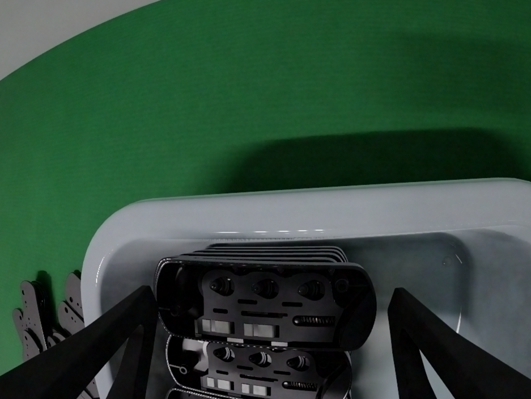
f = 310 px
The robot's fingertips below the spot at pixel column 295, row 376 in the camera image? no
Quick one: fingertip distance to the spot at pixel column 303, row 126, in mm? 107mm
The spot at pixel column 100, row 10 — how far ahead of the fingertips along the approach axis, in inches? 7.5in
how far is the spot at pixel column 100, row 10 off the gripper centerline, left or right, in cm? left by 16.0cm
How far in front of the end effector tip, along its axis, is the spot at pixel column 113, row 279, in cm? 1.1cm
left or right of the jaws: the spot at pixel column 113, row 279 left
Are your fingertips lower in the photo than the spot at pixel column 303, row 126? yes
